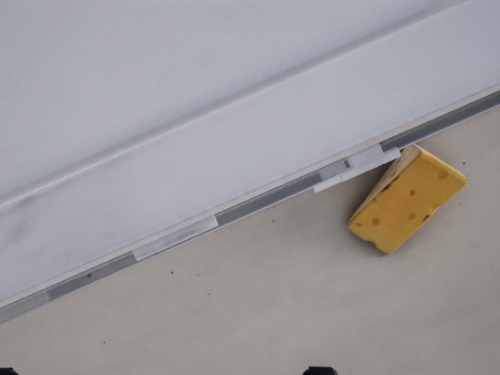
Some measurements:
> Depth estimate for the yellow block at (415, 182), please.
0.315 meters
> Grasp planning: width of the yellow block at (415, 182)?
0.039 meters
